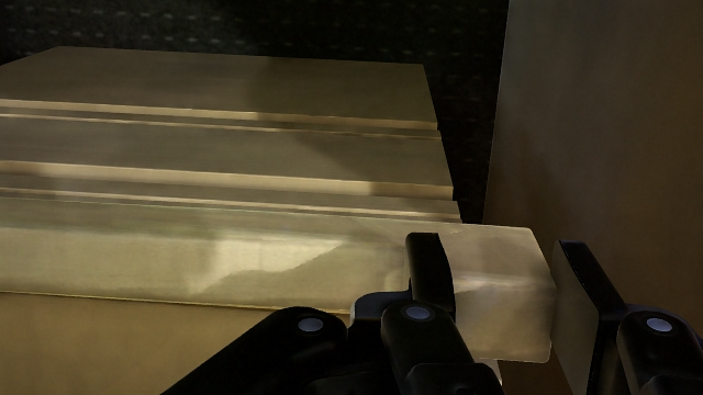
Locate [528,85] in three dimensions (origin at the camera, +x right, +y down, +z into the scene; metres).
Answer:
(0.150, -0.095, 0.629)

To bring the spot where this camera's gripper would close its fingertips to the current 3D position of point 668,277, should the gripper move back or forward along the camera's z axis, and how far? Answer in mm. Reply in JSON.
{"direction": "forward", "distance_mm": 140}

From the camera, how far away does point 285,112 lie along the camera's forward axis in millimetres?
539

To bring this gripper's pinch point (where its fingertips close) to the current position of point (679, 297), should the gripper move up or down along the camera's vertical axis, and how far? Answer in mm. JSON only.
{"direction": "down", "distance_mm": 23}

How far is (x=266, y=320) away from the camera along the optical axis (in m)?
0.121

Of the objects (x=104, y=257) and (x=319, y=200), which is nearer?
(x=104, y=257)

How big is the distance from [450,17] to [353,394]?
0.753 m

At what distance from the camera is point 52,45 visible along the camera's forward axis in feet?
2.817

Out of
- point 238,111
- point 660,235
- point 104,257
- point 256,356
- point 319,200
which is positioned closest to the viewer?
point 256,356

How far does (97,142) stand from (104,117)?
6.0 centimetres

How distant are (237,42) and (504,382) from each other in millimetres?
473

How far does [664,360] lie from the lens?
114 mm

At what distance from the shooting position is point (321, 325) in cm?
12.0

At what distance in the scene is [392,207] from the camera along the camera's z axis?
0.362 m

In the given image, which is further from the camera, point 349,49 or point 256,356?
point 349,49

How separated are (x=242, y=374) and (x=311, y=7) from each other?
30.07 inches

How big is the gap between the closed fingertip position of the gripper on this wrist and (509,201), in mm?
526

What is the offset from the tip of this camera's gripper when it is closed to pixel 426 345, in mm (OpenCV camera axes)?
(-21, 5, -57)

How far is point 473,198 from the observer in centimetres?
89.9

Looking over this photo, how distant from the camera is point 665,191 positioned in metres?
0.322

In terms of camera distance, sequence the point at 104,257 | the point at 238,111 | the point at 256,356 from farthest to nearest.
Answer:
the point at 238,111 → the point at 104,257 → the point at 256,356

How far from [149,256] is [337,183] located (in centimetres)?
21.9

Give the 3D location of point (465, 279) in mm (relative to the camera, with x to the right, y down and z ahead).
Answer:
(25, 18, 166)

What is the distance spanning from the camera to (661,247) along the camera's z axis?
0.321m

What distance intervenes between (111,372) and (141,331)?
0.052 ft

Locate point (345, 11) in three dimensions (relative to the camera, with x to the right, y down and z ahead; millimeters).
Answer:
(-7, -208, 831)
